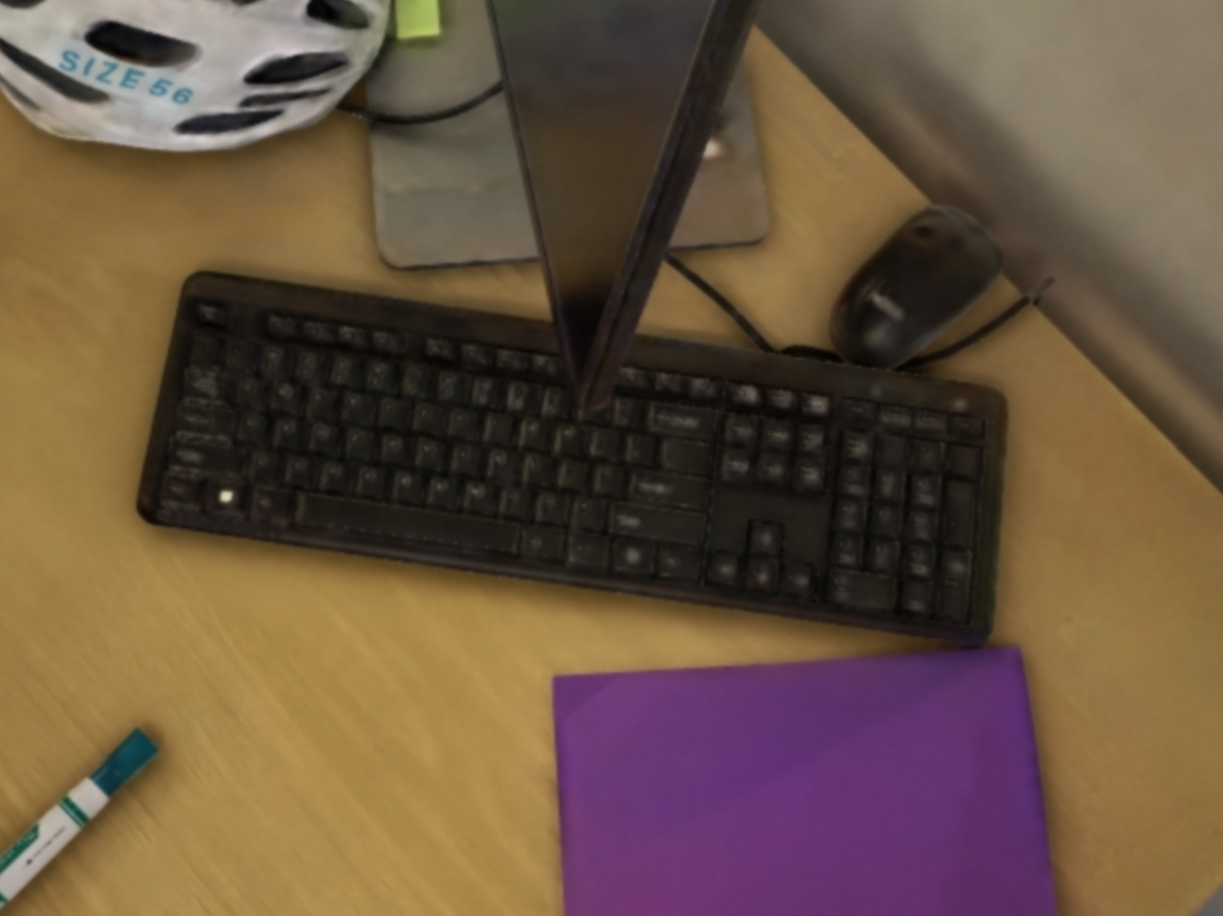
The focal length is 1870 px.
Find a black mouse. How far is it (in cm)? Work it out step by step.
Location: (919, 265)
Endpoints: (872, 252), (947, 327)
Size in the image = sqrt((947 - 872)**2 + (327 - 252)**2) = 106 px
Physical size ~ 5.9 cm
Distance = focal length * physical size / size in the image = 1870 * 5.9 / 106 = 104.1 cm
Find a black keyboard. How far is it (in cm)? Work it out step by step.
Location: (404, 452)
Endpoints: (157, 394), (1002, 518)
Size in the image = sqrt((1002 - 157)**2 + (518 - 394)**2) = 854 px
Physical size ~ 45.0 cm
Distance = focal length * physical size / size in the image = 1870 * 45.0 / 854 = 98.5 cm
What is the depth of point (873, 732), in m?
0.952
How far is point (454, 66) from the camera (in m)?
1.087
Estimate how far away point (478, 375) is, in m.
1.000
